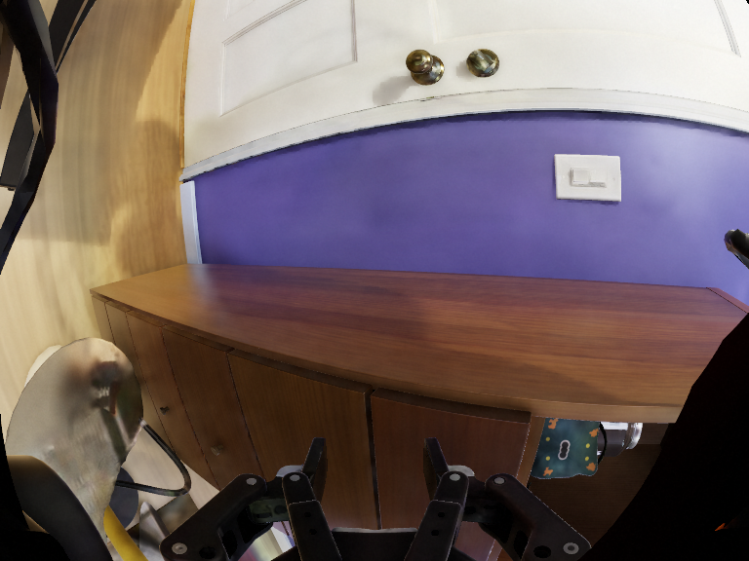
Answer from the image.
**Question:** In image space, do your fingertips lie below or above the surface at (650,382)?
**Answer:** below

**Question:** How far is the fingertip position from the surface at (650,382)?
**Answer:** 217 mm

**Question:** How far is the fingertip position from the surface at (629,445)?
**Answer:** 389 mm

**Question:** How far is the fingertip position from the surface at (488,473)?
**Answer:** 108 mm

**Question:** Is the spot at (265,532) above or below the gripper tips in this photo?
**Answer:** below

